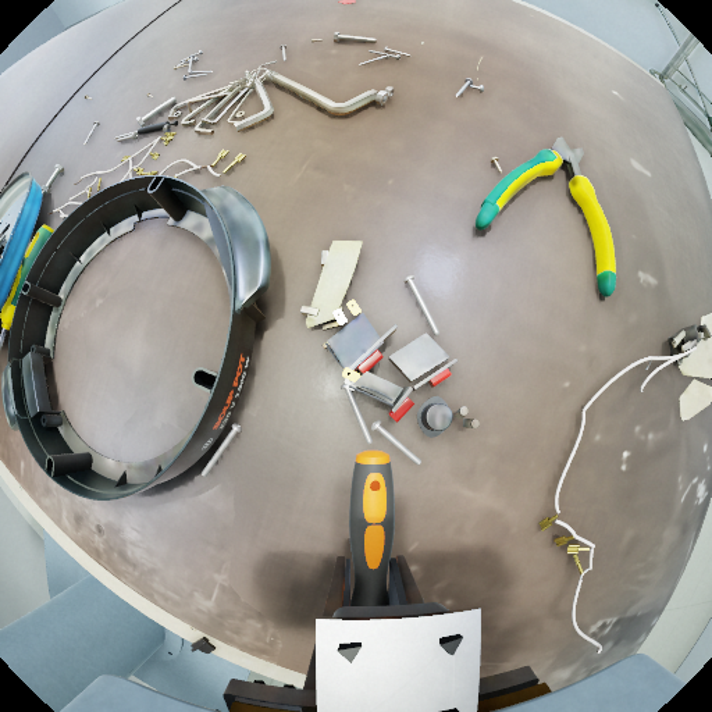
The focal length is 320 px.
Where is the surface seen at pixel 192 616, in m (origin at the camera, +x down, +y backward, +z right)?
(0.194, -0.162, -0.122)

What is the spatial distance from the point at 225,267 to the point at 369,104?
8.11 inches

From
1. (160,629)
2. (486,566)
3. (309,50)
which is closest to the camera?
(486,566)

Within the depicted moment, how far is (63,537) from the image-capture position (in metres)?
0.168

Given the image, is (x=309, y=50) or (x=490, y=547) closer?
(x=490, y=547)

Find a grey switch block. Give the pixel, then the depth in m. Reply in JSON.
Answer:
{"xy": [365, 341], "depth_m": 0.173}

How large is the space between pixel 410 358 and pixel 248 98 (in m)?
0.298

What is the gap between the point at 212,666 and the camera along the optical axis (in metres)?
0.338

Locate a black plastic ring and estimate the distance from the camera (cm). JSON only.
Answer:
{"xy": [22, 373], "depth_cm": 16.0}

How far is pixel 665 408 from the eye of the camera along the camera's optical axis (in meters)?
0.179

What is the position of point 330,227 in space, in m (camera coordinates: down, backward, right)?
(-0.088, -0.207, -0.018)

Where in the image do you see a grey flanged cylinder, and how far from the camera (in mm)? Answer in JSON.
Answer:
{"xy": [435, 422], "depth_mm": 169}

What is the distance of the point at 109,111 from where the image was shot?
24.7 cm

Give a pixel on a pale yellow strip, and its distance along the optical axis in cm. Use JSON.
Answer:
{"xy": [328, 298], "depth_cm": 19.2}

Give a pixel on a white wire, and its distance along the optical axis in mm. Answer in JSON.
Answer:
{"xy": [679, 341], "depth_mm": 166}

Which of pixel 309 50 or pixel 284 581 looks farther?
pixel 309 50

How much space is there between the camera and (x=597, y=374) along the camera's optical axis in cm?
18.6

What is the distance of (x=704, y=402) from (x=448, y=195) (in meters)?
0.317

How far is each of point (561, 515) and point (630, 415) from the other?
9.5cm

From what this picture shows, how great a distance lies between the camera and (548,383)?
0.612 ft

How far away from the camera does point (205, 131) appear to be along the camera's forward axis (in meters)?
0.222

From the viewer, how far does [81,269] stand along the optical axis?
0.659 feet
